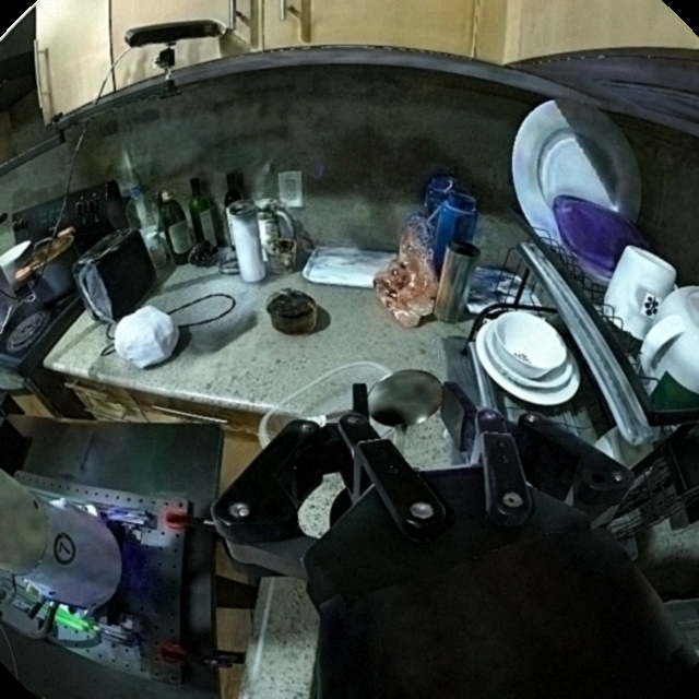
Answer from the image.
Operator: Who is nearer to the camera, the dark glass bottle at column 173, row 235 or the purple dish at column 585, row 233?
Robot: That would be the purple dish.
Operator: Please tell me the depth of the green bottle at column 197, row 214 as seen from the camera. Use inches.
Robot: Somewhere near 34.1 in.
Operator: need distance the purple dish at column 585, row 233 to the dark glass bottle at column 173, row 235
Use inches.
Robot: It's about 41.0 in.
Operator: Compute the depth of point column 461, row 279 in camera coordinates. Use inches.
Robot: Roughly 25.8 in.
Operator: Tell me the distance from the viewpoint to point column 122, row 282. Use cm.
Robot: 71.2 cm or so.
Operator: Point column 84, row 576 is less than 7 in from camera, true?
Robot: no
